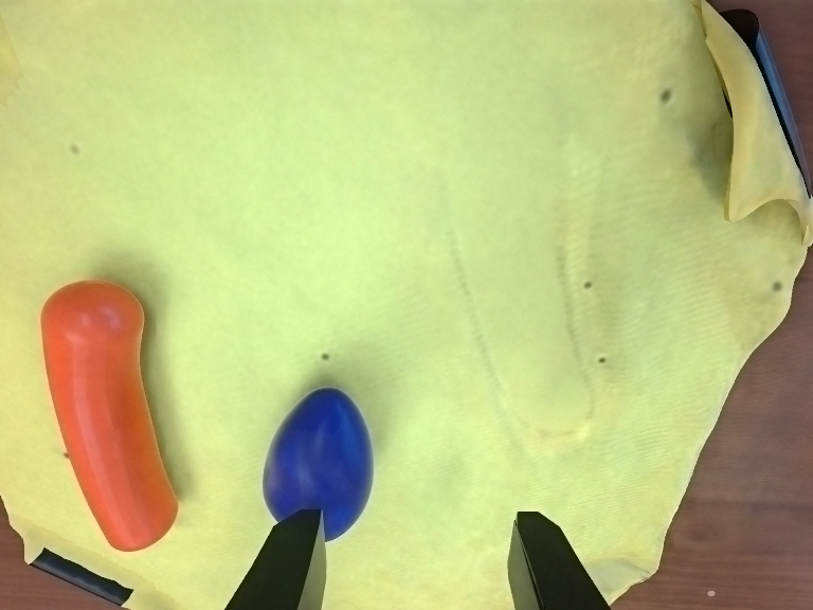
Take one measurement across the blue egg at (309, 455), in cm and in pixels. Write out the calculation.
Actual size ≈ 3.7 cm
Edges: (272, 440), (372, 482)
Size in the image = √((372 - 272)² + (482 - 440)²) = 108 px
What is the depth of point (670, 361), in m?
0.144
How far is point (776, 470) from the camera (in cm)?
17.2
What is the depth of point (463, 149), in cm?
11.2
